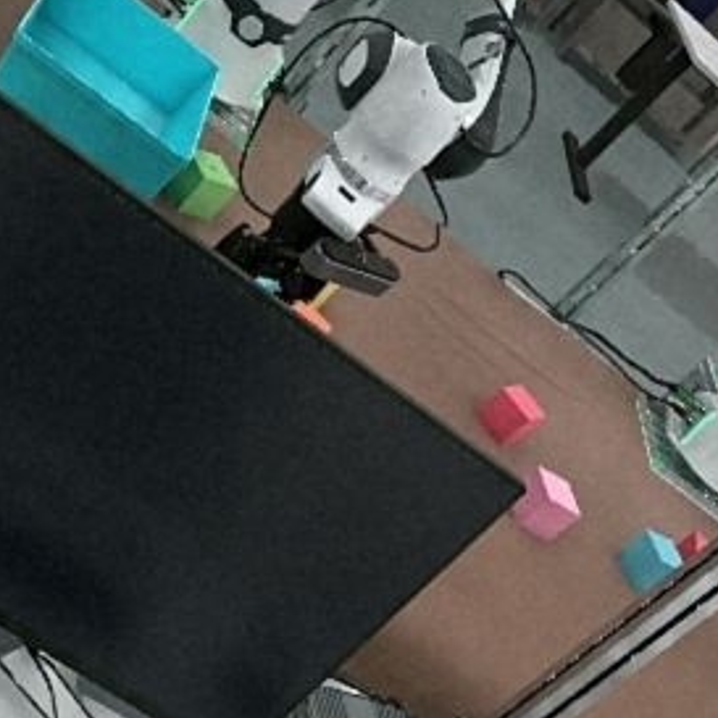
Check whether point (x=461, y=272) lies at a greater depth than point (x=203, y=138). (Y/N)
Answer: Y
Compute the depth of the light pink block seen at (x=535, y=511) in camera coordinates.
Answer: That's 1.95 m.
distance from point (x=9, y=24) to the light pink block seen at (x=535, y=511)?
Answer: Looks like 0.92 m.
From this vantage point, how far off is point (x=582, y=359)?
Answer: Somewhere near 2.58 m.
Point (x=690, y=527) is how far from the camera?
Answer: Approximately 2.39 m.
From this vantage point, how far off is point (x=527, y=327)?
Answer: That's 2.50 m.
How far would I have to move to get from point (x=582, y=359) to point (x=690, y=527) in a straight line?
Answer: About 0.36 m, straight-line.
